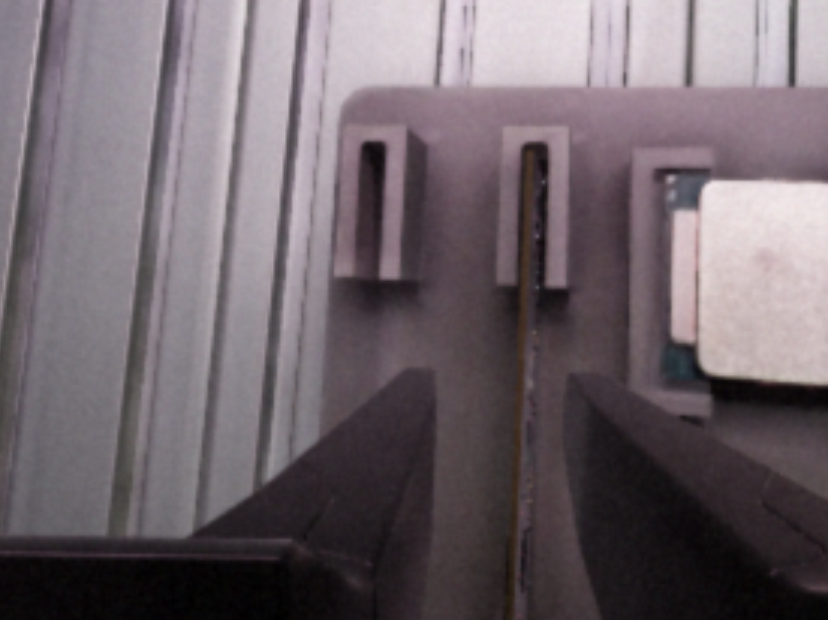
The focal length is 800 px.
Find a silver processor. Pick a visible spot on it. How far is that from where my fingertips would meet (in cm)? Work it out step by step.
Where the fingertips would meet: at (498, 409), depth: about 10.7 cm
Silver processor: at (805, 254), depth: about 16.9 cm
Ahead = object depth - fingertip depth = 16.9 - 10.7 = 6.2 cm
Right of the fingertips: about 6.9 cm
Down from the fingertips: about -1.6 cm
Straight-line distance = sqrt(ahead^2 + right^2 + down^2) = sqrt(6.2^2 + 6.9^2 + (-1.6)^2) = 9.4 cm
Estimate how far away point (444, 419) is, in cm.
19.4
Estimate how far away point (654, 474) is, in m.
0.073
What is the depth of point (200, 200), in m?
0.220
